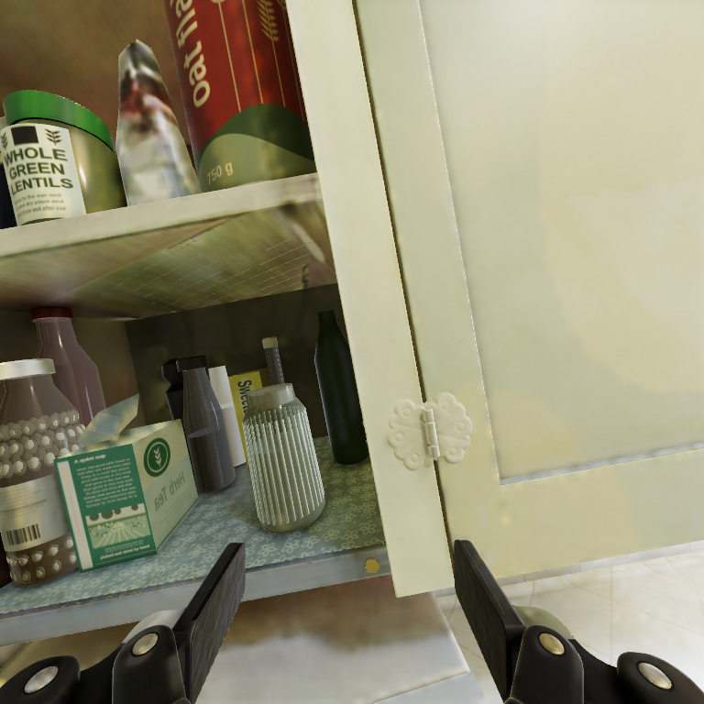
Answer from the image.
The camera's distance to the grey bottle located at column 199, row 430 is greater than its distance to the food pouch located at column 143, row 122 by 122 mm.
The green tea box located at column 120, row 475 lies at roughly 256 mm from the camera.
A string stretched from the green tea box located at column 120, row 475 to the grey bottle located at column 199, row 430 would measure 109 mm.
